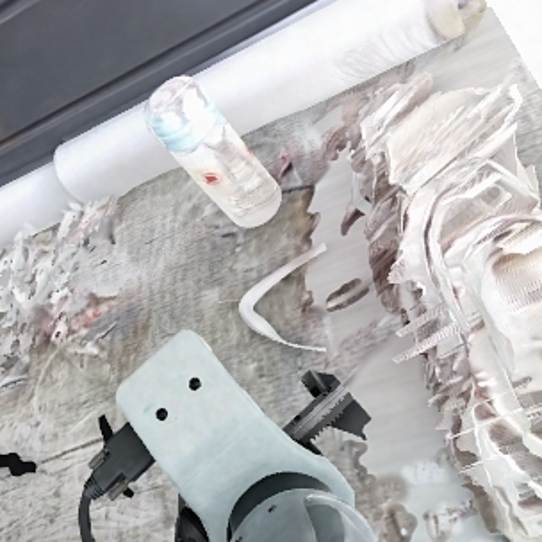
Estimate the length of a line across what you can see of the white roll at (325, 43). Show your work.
Physical size ≈ 9.8 cm
Opposite edges: (311, 14), (348, 88)
Size in pixels = √((348 - 311)² + (88 - 14)²) = 83 px
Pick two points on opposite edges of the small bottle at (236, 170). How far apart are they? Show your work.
Physical size ≈ 6.5 cm
Opposite edges: (209, 196), (254, 155)
Size in pixels = √((254 - 209)² + (196 - 155)²) = 61 px
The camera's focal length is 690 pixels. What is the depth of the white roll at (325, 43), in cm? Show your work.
Depth = focal length · physical size / size in pixels = 690 · 9.8 / 83 = 81.5 cm
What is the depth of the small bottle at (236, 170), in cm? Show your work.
Depth = focal length · physical size / size in pixels = 690 · 6.5 / 61 = 73.5 cm
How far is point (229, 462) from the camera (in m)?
0.290
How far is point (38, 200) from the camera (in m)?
0.916
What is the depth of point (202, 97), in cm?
66.4
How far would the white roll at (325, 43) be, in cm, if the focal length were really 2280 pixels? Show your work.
Depth = focal length · physical size / size in pixels = 2280 · 9.8 / 83 = 269.2 cm
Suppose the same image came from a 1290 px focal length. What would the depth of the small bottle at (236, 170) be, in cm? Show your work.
Depth = focal length · physical size / size in pixels = 1290 · 6.5 / 61 = 137.5 cm
